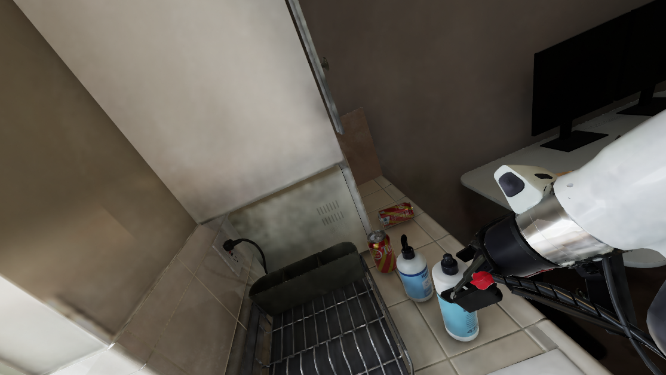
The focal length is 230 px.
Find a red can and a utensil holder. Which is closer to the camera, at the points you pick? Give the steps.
Red can: at (387, 261), depth ~ 65.3 cm
Utensil holder: at (313, 274), depth ~ 58.4 cm
Comparison: 58.4 < 65.3
Closer to the camera: utensil holder
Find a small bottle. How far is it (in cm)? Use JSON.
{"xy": [423, 290], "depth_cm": 54.4}
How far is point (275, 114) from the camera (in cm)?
47.2
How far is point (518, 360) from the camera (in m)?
0.409
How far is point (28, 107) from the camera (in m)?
0.308
